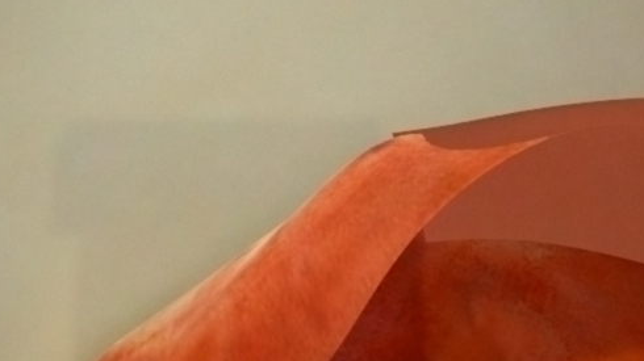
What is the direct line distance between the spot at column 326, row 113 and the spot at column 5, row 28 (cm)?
13.1 centimetres
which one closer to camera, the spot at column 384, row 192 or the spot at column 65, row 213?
the spot at column 384, row 192
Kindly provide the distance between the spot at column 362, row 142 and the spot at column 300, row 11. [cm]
6.5 centimetres
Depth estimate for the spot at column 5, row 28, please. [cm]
32.8 centimetres
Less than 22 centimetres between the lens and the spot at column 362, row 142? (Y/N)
N
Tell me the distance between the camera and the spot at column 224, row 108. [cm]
30.9 centimetres
